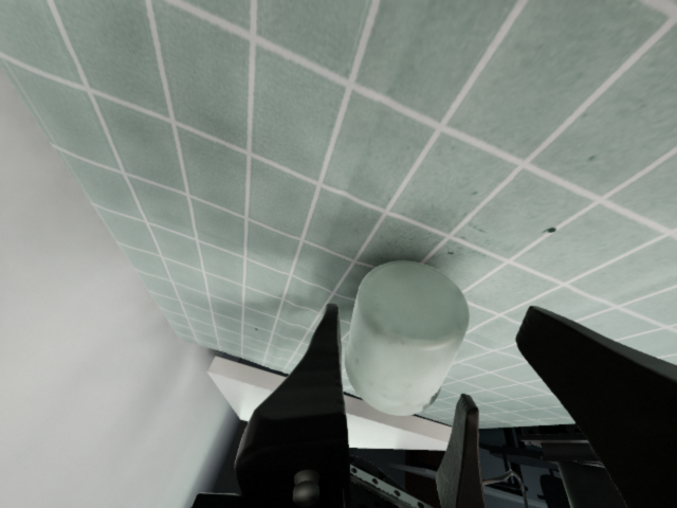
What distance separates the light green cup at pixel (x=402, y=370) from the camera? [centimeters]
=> 12.4 centimeters
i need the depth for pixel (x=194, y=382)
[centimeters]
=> 61.7 centimeters
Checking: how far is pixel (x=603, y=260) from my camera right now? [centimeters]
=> 12.6 centimeters
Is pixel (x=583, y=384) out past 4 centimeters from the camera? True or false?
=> true
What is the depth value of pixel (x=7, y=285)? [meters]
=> 0.154 meters
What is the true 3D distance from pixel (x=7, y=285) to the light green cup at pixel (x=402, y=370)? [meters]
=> 0.251 meters
